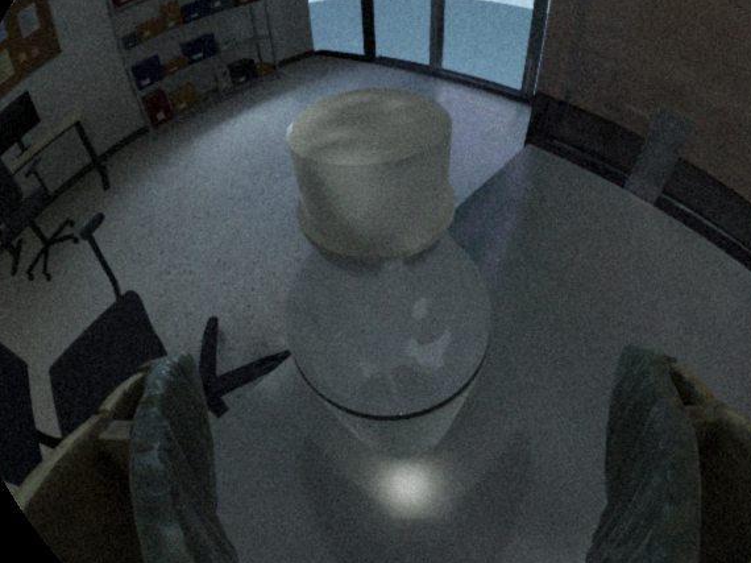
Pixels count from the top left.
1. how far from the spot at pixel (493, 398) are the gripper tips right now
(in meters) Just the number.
0.143
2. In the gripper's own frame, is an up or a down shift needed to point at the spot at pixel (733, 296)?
down
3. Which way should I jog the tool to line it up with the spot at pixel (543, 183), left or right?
right
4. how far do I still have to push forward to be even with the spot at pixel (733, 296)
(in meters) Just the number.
0.149
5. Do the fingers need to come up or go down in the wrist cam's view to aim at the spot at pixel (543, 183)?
up
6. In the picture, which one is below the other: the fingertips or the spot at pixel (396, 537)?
the spot at pixel (396, 537)
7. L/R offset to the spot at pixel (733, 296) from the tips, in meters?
right 0.388
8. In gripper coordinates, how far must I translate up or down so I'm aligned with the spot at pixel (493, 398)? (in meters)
down 0.085
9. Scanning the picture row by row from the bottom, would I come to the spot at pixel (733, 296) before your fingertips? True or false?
false
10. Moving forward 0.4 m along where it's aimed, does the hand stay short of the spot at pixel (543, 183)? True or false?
false
